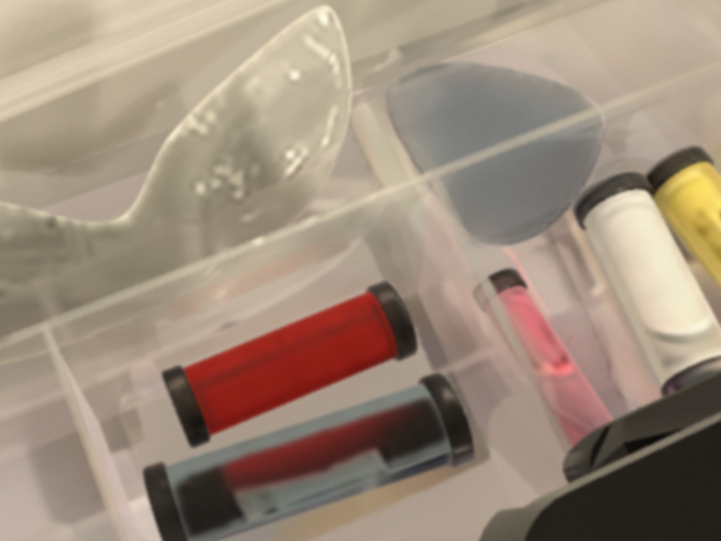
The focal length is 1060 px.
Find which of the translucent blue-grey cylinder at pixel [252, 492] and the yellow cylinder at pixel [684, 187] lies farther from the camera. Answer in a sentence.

Given the translucent blue-grey cylinder at pixel [252, 492] and the yellow cylinder at pixel [684, 187], the farther one from the lens is the yellow cylinder.

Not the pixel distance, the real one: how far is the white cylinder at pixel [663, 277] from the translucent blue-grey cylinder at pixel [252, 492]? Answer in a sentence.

Between the white cylinder at pixel [663, 277] and the translucent blue-grey cylinder at pixel [252, 492], the distance is 10.2 cm.

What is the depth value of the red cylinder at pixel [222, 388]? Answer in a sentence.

The depth of the red cylinder at pixel [222, 388] is 22.8 cm.

